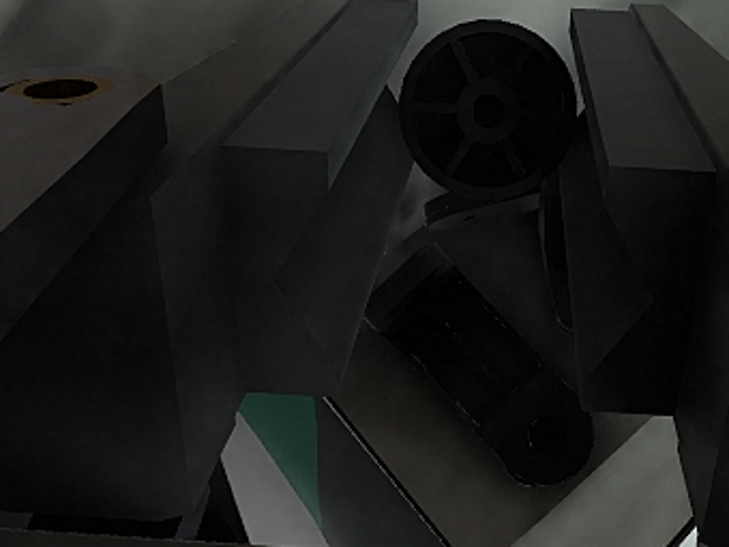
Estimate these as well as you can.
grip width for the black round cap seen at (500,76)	2.3 cm
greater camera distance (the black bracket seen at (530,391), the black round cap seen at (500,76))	the black bracket
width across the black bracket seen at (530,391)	3.5 cm
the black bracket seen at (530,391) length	9.2 cm
